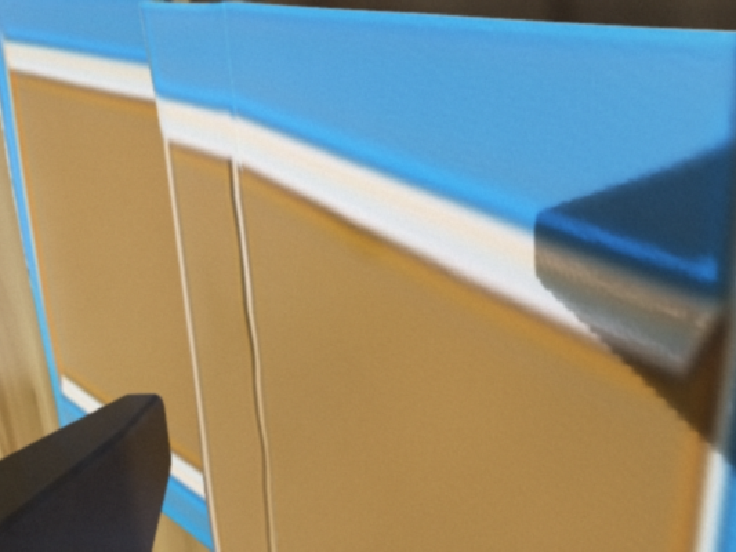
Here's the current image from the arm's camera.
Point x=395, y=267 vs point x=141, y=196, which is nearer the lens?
point x=395, y=267

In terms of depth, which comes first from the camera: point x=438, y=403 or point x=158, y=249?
point x=438, y=403

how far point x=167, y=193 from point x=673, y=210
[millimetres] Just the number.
261

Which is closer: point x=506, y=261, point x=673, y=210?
point x=673, y=210

